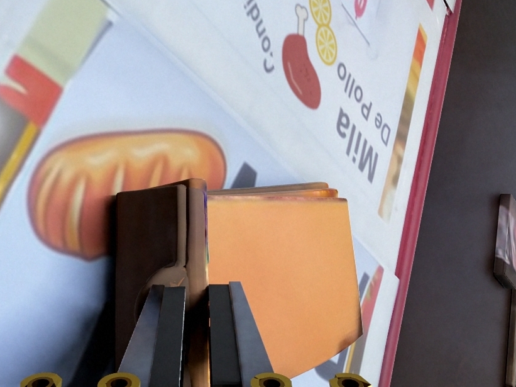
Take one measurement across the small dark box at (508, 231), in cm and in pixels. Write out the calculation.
Physical span: about 12.0 cm
Edges: (504, 286), (511, 194)
Apparent span = sqrt((511 - 504)^2 + (286 - 194)^2) = 92 px
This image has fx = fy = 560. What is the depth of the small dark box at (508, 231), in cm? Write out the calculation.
Distance from the camera = focal length * physical span / apparent span = 560 * 12.0 / 92 = 73.0 cm
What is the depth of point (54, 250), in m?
0.244
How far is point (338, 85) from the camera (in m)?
0.430
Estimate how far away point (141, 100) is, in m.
0.282
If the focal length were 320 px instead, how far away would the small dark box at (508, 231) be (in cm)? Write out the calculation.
Distance from the camera = focal length * physical span / apparent span = 320 * 12.0 / 92 = 41.7 cm
